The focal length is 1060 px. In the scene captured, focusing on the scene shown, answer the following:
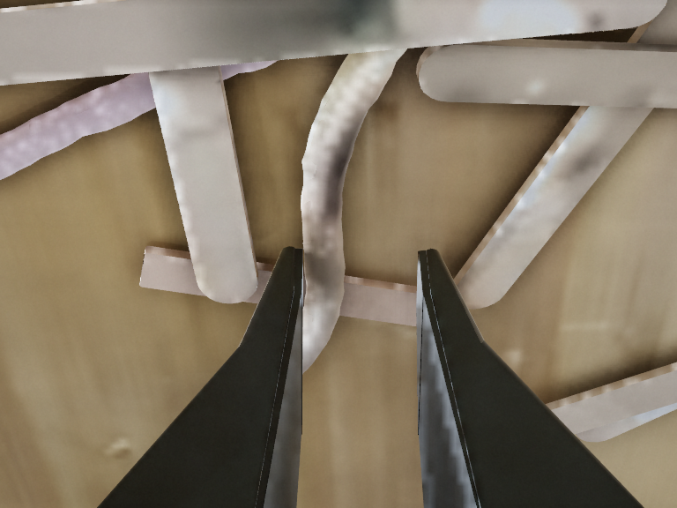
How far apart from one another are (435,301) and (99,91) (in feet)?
0.19

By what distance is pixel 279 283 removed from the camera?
5.95 inches

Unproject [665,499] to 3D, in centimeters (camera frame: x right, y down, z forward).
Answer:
(7.3, 5.4, 23.5)

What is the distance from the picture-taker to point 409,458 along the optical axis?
8.73 inches

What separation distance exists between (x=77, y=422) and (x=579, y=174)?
0.364ft

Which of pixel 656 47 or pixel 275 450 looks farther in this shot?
pixel 656 47

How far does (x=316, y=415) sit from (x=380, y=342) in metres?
0.03

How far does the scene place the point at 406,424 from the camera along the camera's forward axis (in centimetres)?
21.4

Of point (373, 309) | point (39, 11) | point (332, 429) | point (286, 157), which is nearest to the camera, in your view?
point (39, 11)

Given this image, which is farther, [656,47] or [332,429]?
[332,429]

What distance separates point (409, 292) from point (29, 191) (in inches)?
2.58

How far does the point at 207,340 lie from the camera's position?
195mm

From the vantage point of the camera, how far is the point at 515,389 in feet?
0.42

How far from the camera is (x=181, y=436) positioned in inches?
4.75

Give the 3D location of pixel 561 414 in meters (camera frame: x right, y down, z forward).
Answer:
(0.043, 0.031, 0.206)

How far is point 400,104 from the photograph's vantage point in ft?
0.52

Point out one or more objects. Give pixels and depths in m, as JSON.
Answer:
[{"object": "cream pipe cleaner", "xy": [332, 154], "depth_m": 0.147}]

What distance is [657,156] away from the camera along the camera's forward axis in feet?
0.55
